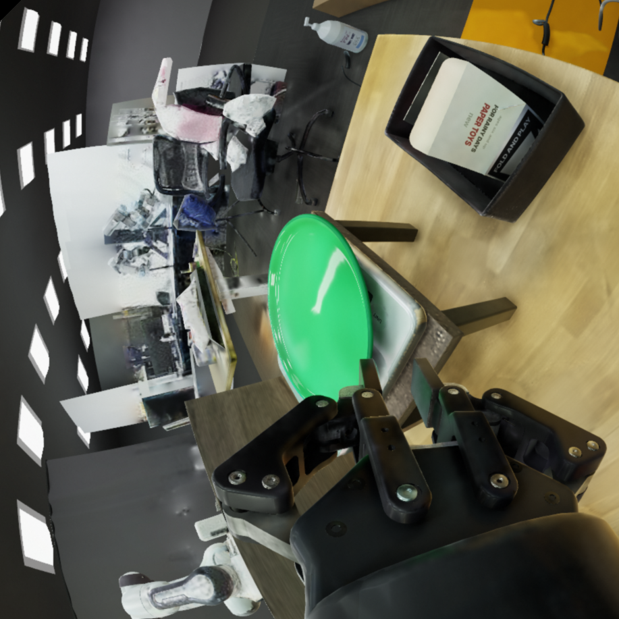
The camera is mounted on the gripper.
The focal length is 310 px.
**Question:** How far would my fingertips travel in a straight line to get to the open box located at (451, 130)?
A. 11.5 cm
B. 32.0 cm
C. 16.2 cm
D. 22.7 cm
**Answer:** C

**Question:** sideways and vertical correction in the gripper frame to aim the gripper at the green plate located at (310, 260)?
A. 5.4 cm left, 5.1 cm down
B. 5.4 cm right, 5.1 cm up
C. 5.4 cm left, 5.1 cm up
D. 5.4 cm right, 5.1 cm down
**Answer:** C

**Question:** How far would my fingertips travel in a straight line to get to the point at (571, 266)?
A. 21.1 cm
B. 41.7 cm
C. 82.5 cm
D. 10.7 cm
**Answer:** A

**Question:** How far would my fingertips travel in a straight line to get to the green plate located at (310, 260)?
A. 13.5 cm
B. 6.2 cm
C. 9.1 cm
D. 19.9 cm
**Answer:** A

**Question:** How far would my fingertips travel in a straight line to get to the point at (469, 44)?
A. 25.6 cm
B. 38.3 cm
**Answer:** B

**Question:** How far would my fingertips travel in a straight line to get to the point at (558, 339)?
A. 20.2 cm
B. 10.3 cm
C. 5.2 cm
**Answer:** A

